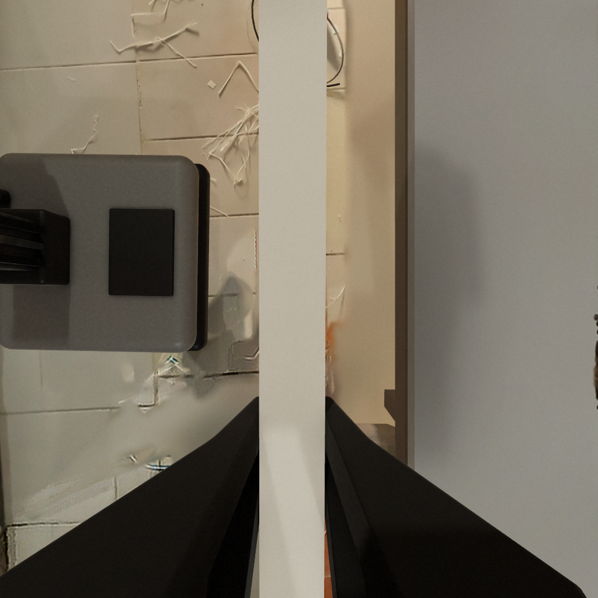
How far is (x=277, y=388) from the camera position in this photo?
8.9 cm

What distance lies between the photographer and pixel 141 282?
816 mm

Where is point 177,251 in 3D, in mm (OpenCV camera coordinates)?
(-282, -110, 822)

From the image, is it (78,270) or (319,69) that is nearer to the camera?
(319,69)

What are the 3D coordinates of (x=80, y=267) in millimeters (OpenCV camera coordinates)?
(-507, -72, 824)

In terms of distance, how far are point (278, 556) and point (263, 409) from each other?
38 mm

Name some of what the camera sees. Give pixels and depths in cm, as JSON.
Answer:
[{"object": "long white strip", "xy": [296, 218], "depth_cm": 8.7}]

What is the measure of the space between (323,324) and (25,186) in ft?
3.312

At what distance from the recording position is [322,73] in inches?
3.40

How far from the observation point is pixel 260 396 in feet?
0.292

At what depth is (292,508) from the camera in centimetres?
9.0

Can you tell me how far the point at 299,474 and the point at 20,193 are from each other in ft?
3.344

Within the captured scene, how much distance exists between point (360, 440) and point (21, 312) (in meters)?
1.001

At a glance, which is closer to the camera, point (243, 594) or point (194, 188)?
point (243, 594)

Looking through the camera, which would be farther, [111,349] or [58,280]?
[111,349]

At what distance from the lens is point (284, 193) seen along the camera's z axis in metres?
0.087

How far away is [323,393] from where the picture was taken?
0.089 m

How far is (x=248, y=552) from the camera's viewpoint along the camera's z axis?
0.081 meters
